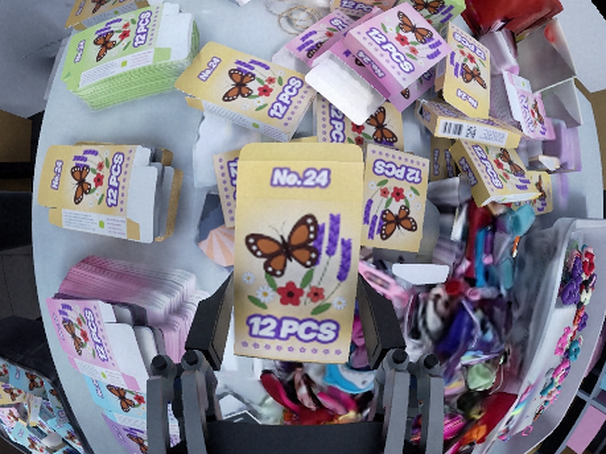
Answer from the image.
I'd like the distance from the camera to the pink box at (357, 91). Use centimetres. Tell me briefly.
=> Somewhere near 20.7 centimetres.
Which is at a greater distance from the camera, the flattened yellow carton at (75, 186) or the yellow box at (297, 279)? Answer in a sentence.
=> I think the flattened yellow carton.
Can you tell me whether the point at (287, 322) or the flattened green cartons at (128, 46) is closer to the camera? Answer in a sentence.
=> That would be the point at (287, 322).
